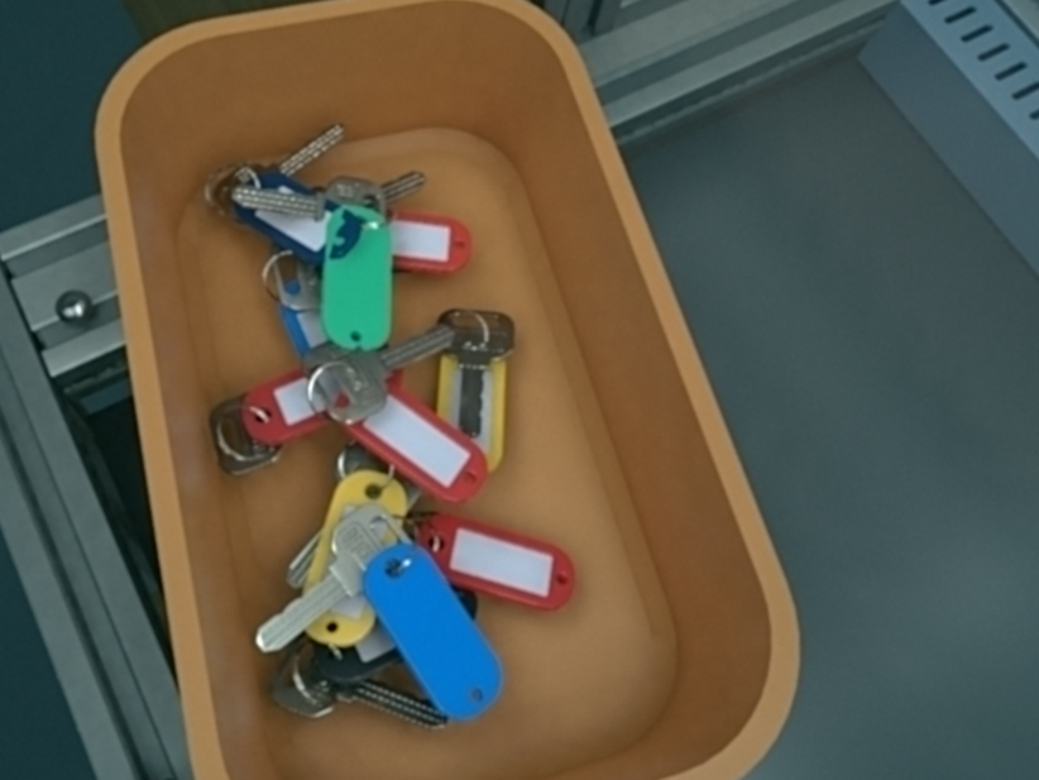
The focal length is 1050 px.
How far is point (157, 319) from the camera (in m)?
0.29
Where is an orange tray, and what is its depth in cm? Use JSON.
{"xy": [359, 587], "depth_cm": 29.4}
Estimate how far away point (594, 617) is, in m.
0.33
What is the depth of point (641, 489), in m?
0.33
